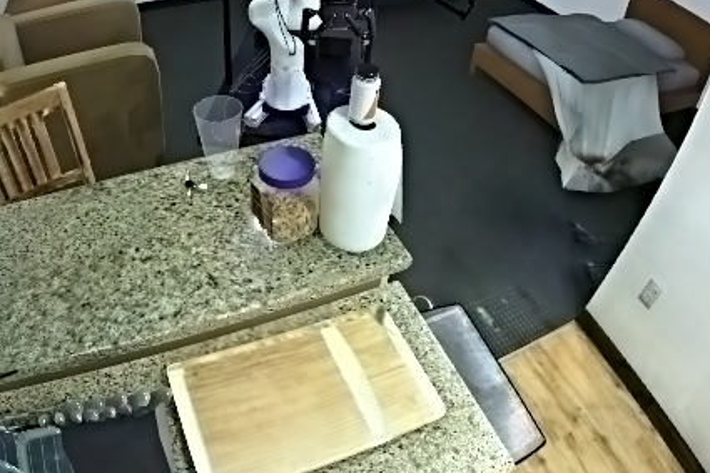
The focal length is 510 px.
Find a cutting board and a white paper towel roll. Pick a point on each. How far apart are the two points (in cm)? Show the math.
Cutting board: pixel (293, 381), depth ≈ 93.7 cm
White paper towel roll: pixel (353, 161), depth ≈ 89.8 cm
Offset in the image plane ≈ 42.9 cm
Depth offset = 93.7 - 89.8 = 3.9 cm
Total distance = √(offset in the image plane² + depth offset²) = √(42.9² + 3.9²) = 43.1 cm
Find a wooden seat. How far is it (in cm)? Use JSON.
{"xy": [47, 102], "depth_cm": 142.6}
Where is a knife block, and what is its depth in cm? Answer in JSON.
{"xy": [104, 462], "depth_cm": 70.0}
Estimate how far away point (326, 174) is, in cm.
96.9
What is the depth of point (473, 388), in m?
1.152
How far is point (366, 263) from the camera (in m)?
1.044
